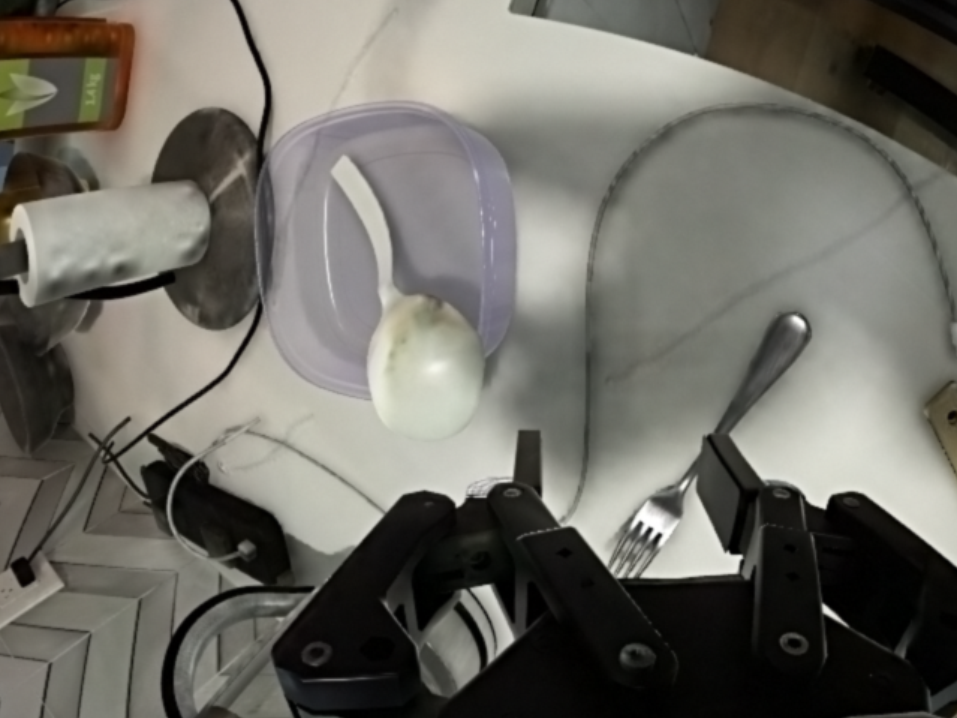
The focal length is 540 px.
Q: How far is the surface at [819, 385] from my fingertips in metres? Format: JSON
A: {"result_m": 0.155}
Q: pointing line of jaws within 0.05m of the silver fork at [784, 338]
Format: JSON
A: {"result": false}
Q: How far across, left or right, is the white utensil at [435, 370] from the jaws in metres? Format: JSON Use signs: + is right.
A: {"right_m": -0.075}
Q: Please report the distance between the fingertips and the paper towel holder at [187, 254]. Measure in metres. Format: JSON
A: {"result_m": 0.384}
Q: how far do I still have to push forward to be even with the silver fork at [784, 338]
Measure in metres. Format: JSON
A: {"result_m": 0.098}
